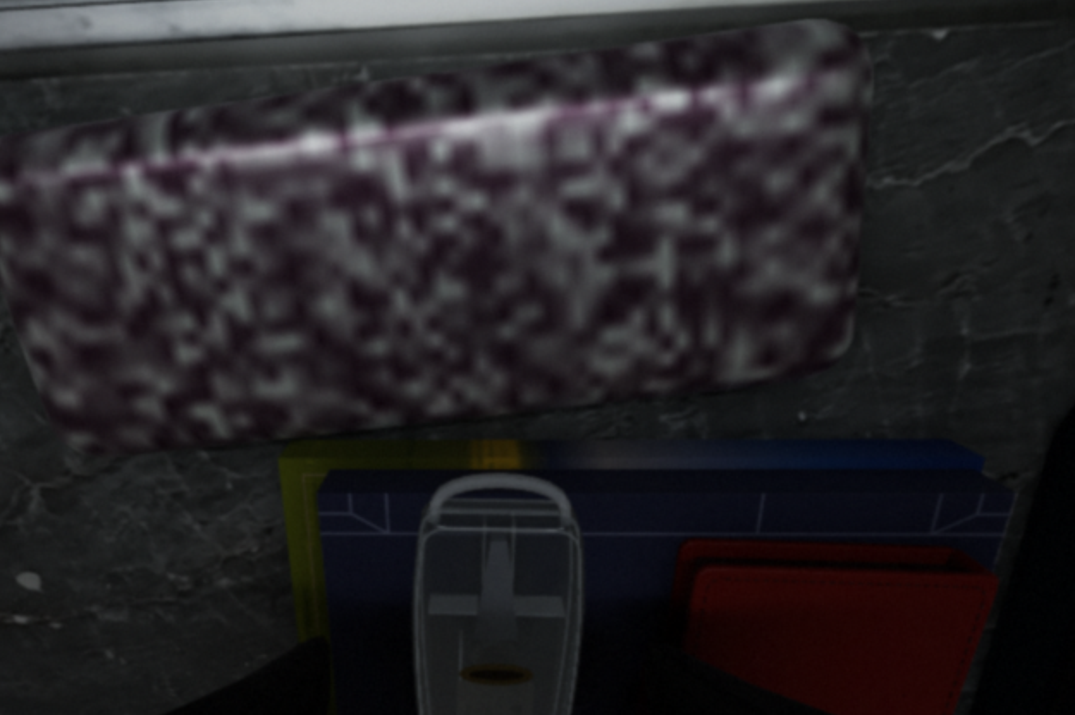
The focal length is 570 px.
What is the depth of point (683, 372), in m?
0.131
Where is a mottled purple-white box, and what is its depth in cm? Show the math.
Position in the image: (195, 299)
Edge pixels: (8, 313), (864, 191)
Size in the image = sqrt((864 - 8)**2 + (313 - 191)**2) = 865 px
True size ~ 18.6 cm
Distance from the camera = focal length * true size / size in the image = 570 * 18.6 / 865 = 12.3 cm
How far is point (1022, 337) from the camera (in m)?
0.163
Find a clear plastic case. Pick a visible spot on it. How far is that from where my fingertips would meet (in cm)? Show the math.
Where the fingertips would meet: pixel (488, 672), depth ~ 13.0 cm
Clear plastic case: pixel (497, 585), depth ~ 13.8 cm
Forward = object depth - fingertip depth = 13.8 - 13.0 = 0.8 cm
Right of the fingertips ~ 0.3 cm
Down from the fingertips ~ -1.6 cm
Distance = sqrt(forward**2 + right**2 + down**2) = sqrt(0.8**2 + 0.3**2 + (-1.6)**2) = 1.8 cm
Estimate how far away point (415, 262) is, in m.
0.124
